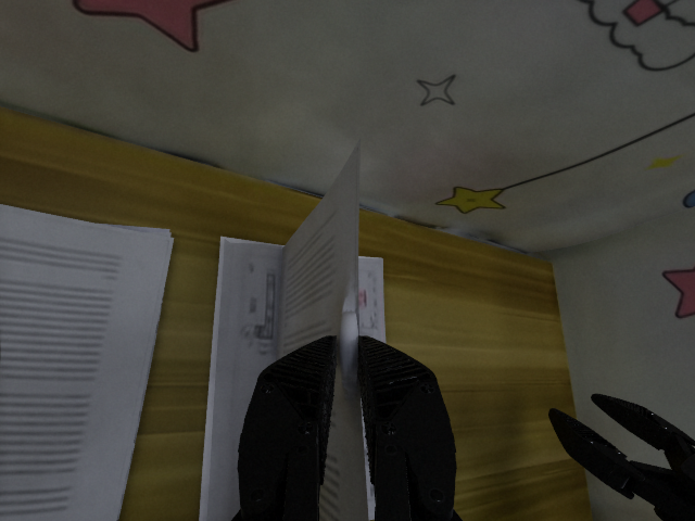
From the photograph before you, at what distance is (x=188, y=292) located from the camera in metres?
0.353

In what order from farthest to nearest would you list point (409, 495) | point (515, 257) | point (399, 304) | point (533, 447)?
point (515, 257)
point (533, 447)
point (399, 304)
point (409, 495)

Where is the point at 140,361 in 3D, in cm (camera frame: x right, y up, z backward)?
(-18.3, -9.0, -31.3)

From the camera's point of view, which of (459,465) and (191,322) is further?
(459,465)

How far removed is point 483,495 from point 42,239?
0.585 meters

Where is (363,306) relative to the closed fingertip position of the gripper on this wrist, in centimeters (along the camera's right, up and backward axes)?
(2.0, -1.6, -26.8)

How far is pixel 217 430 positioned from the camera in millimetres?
331

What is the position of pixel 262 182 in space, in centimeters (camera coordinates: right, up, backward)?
(-10.3, 9.4, -42.7)

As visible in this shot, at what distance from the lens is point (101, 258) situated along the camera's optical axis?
1.042 feet

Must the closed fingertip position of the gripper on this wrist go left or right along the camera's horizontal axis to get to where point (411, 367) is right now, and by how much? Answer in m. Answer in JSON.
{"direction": "right", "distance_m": 0.026}

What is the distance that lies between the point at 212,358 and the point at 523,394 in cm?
49.3

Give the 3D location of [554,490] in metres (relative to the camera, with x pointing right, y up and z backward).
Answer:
(0.324, -0.360, -0.554)

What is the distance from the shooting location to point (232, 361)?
13.89 inches

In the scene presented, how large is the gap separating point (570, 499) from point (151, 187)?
2.469ft

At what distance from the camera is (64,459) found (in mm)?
272

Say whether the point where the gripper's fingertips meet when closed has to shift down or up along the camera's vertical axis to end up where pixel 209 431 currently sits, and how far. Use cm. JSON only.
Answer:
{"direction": "down", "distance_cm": 11.7}

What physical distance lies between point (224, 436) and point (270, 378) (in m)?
0.245

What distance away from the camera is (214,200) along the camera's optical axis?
0.391m

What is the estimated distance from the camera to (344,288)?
8.25 inches

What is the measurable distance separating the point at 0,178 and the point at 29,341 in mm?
142

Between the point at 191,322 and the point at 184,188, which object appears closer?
the point at 191,322

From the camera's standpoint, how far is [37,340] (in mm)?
281

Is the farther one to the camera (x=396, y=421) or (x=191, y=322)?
(x=191, y=322)

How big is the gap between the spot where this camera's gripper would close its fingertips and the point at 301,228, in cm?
18.1

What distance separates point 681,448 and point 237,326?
1.593 ft

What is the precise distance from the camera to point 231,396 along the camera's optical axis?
344 millimetres

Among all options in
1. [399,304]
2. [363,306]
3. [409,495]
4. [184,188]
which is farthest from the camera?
[399,304]
